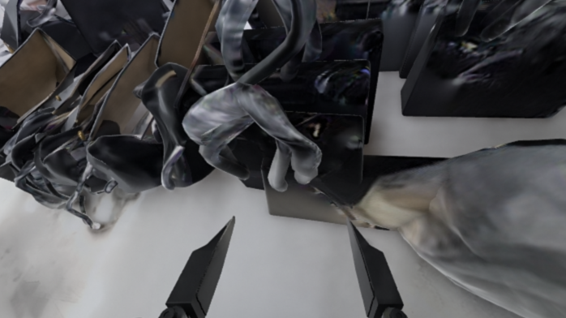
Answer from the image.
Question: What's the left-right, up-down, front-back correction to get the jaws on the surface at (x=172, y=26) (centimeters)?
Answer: left 17.1, up 12.6, forward 23.9

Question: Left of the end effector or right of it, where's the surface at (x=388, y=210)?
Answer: right

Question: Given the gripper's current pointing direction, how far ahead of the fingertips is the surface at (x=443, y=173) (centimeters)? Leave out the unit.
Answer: 8.4

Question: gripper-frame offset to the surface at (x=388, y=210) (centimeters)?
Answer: right 12.8, down 9.3, forward 10.8

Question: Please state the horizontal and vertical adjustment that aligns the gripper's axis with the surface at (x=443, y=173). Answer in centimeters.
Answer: right 16.4, down 1.7

